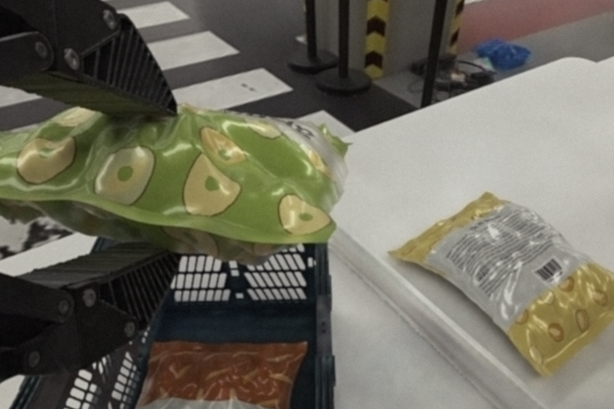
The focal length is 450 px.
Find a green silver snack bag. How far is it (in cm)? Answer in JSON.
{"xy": [217, 189], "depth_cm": 15.0}
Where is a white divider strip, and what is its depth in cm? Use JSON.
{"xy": [456, 350], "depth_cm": 47.7}
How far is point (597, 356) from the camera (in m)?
0.493
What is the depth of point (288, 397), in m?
0.418
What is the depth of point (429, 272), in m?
0.586
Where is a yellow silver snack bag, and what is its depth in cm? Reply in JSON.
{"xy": [491, 249], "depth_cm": 51.8}
